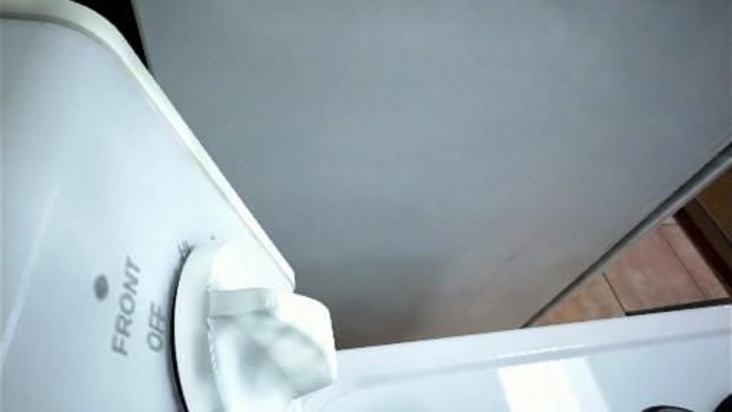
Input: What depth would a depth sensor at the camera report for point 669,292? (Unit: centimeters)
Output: 151.7 cm or so.
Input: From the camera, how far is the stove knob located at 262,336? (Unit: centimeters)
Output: Estimated at 9.5 cm.
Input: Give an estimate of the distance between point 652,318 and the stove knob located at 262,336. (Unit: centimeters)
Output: Approximately 36.8 cm.
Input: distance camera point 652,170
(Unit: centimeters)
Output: It's about 58.7 cm away.
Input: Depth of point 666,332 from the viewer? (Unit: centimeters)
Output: Point 666,332 sits about 34.7 cm away.
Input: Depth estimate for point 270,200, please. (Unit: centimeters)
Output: It's 49.9 cm away.
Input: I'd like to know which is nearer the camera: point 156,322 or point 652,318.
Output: Point 156,322 is closer.
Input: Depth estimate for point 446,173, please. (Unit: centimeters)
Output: Somewhere near 51.4 cm.
